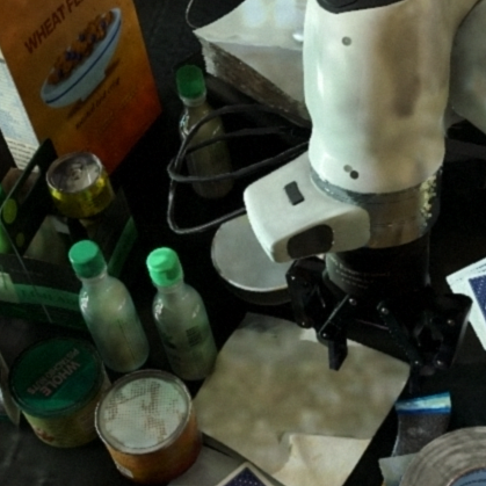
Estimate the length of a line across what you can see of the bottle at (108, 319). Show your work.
Physical size ≈ 4.7 cm
Edges: (88, 328), (135, 309)
Size in pixels = √((135 − 88)² + (328 − 309)²) = 51 px
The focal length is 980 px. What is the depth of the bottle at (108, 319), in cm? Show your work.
Depth = focal length × physical size ÷ size in pixels = 980 × 4.7 ÷ 51 = 90.3 cm
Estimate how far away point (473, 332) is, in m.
0.963
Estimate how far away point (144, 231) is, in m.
1.074
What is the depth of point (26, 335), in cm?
100.3
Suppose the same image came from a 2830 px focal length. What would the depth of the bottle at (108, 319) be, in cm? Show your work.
Depth = focal length × physical size ÷ size in pixels = 2830 × 4.7 ÷ 51 = 260.8 cm
